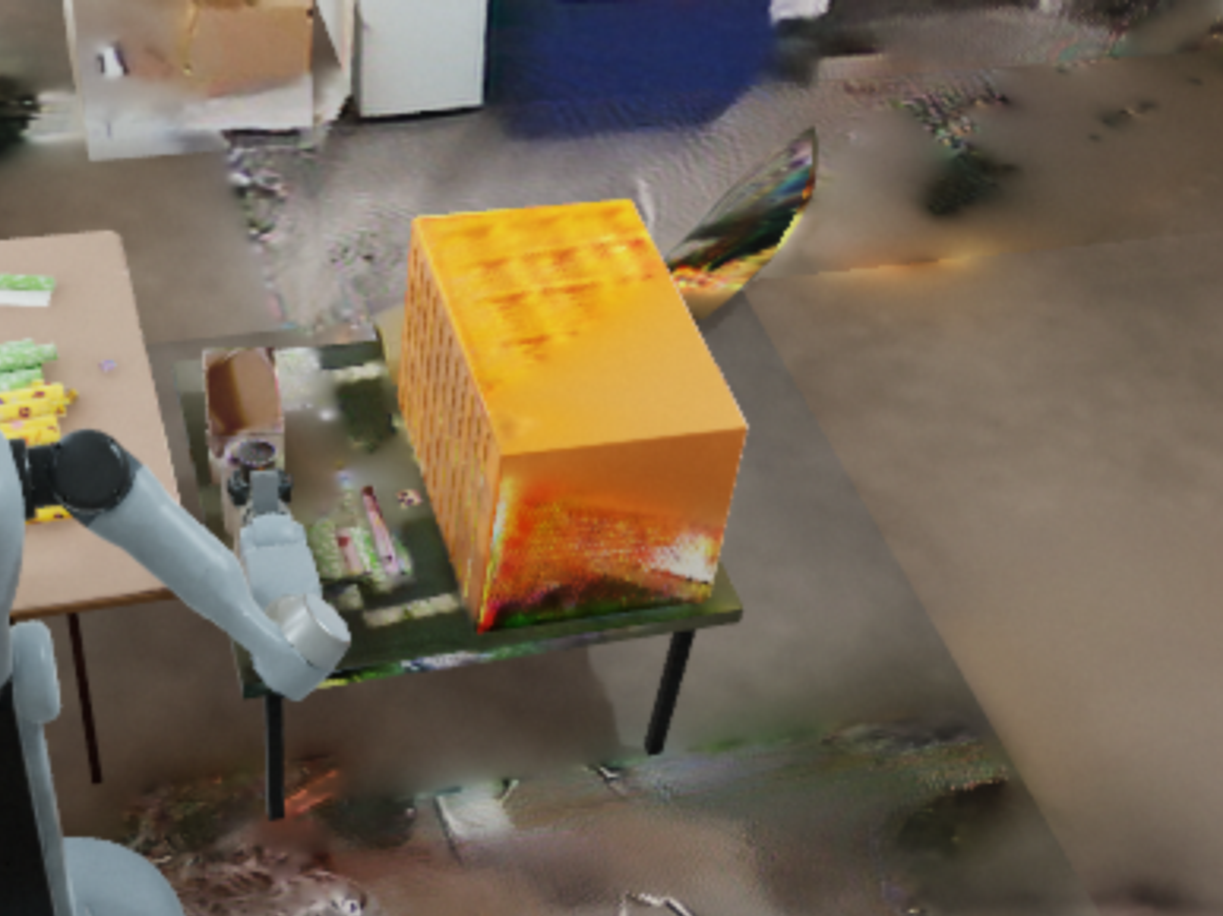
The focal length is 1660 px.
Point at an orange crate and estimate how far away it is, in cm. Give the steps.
Position in the image: (545, 345)
Endpoints: (544, 205), (601, 615)
Apparent size = sqrt((601 - 544)**2 + (615 - 205)**2) = 414 px
Physical size ~ 76.8 cm
Distance = focal length * physical size / apparent size = 1660 * 76.8 / 414 = 307.9 cm
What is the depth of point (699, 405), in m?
2.749
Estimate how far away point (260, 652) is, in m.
2.097
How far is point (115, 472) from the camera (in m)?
2.034
